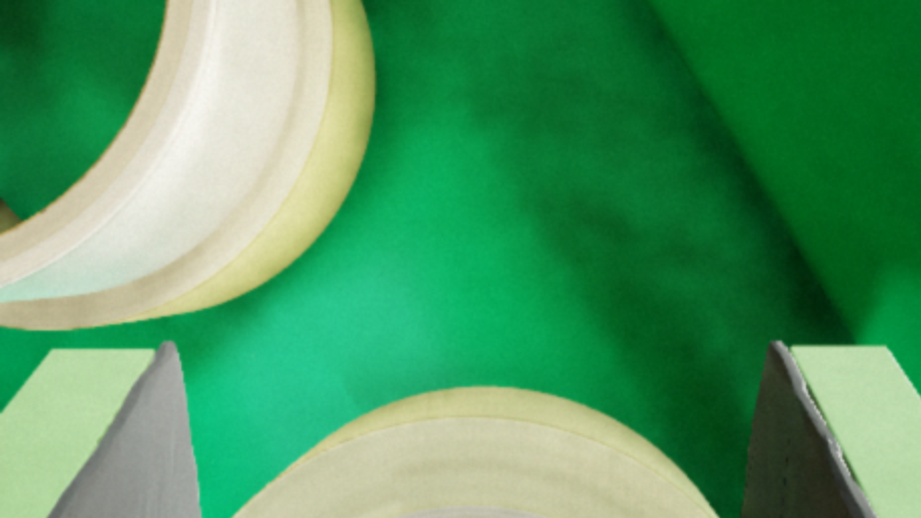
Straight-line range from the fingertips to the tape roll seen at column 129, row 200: 3.2 inches.
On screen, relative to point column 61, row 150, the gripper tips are lower.
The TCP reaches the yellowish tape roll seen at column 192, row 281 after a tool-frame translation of 2.0 inches to the left, 1.1 inches down and 4.3 inches forward.
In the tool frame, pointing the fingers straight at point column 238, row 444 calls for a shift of 2.2 inches to the left and 3.0 inches down.
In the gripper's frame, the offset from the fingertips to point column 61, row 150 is 3.6 inches to the left, 0.8 inches down and 6.5 inches forward.
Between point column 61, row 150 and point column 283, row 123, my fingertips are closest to point column 283, row 123.
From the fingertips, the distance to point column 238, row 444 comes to 6.8 inches.
